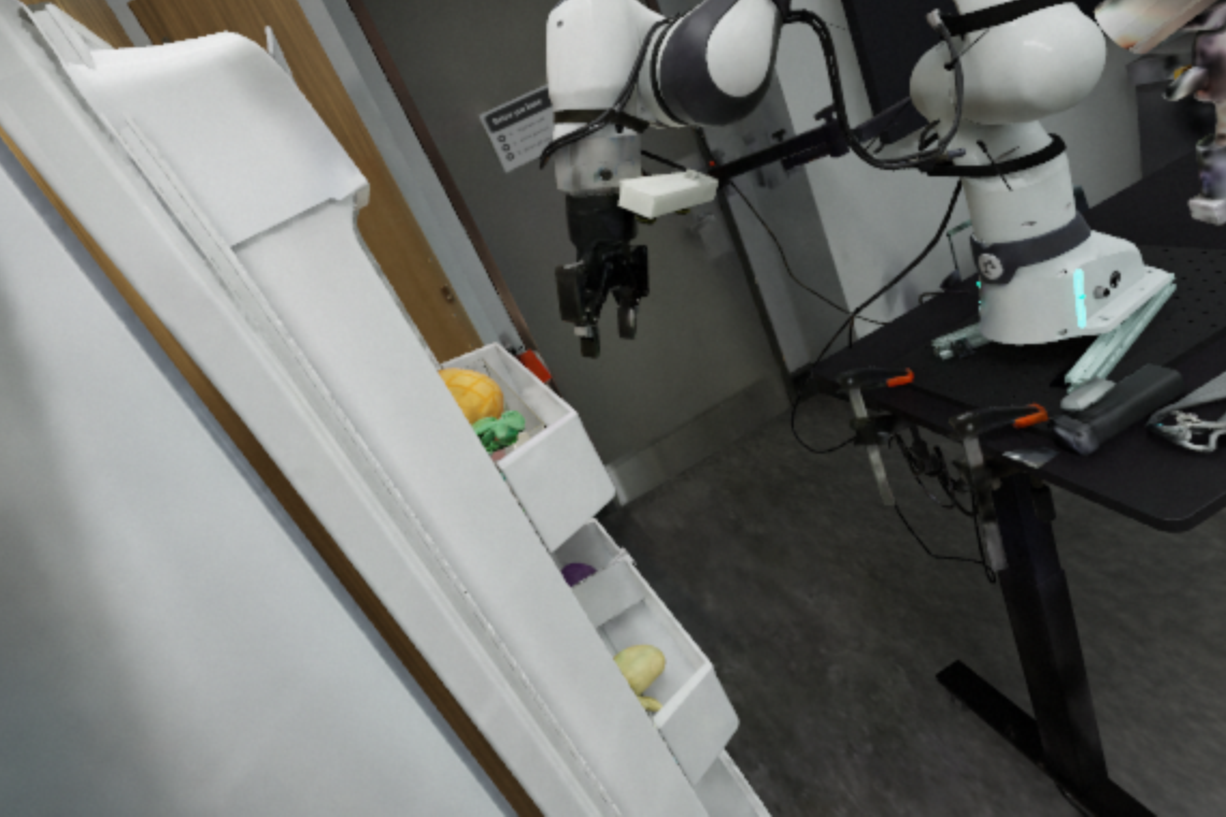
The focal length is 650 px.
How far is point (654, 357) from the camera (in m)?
2.710
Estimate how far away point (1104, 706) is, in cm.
137.7
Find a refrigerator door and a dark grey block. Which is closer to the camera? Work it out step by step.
Refrigerator door: pixel (205, 117), depth ≈ 40.3 cm
Dark grey block: pixel (1100, 400), depth ≈ 73.9 cm
Depths: 40.3 < 73.9
Closer: refrigerator door
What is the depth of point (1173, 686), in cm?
135.4
